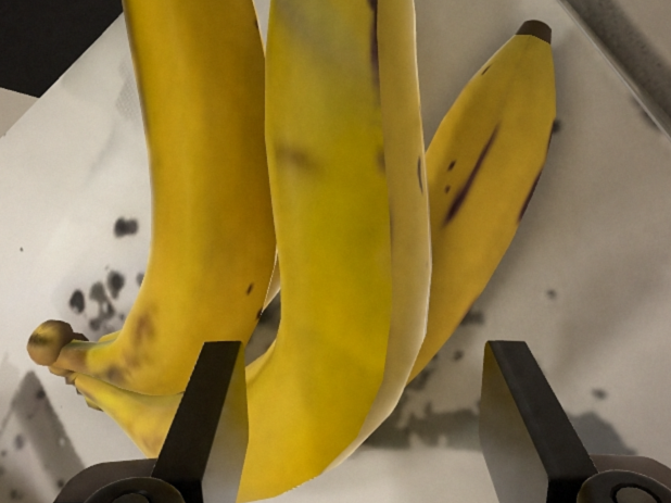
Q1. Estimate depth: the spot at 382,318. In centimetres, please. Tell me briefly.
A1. The spot at 382,318 sits about 14.0 centimetres away.

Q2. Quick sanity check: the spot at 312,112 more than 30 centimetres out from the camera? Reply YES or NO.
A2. NO.

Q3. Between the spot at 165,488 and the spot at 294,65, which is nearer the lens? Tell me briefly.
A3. Closer: the spot at 165,488

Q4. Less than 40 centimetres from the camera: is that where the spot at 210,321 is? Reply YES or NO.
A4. YES.

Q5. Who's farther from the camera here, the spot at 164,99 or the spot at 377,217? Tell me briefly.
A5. The spot at 164,99 is further.

